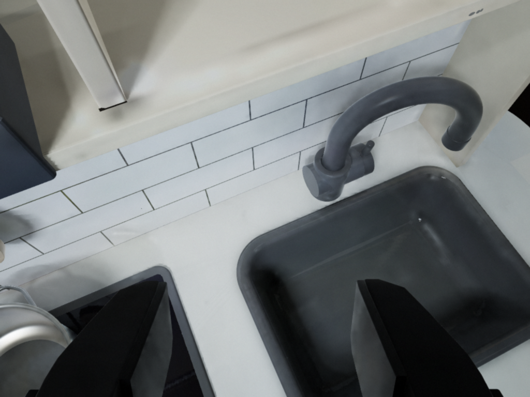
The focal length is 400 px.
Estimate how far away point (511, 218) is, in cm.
38.8
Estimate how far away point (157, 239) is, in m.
0.385
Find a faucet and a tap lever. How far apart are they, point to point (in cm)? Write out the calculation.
Faucet: pixel (314, 177), depth ≈ 36.5 cm
Tap lever: pixel (368, 161), depth ≈ 37.6 cm
Offset in the image plane ≈ 5.4 cm
Depth offset = 37.6 − 36.5 = 1.1 cm
Straight-line distance = √(offset in the image plane² + depth offset²) = √(5.4² + 1.1²) = 5.5 cm
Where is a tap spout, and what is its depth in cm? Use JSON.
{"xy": [352, 117], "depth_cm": 30.2}
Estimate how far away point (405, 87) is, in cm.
28.4
